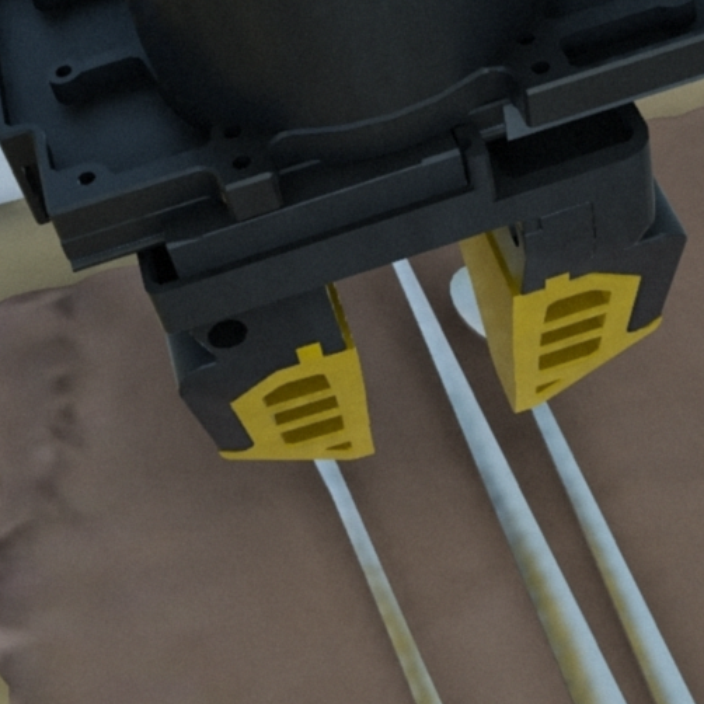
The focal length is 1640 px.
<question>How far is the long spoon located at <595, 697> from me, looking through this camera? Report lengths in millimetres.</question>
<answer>283</answer>
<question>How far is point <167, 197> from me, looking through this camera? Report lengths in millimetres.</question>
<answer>213</answer>
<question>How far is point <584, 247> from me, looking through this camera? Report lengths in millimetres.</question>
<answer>231</answer>
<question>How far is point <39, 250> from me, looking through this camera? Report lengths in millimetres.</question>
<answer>385</answer>
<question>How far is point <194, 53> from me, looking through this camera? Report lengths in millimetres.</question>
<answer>208</answer>
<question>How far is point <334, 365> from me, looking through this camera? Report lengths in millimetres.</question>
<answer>246</answer>
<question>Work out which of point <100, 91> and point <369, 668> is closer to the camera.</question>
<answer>point <100, 91></answer>
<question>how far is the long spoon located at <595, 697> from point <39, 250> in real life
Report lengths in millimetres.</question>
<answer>175</answer>
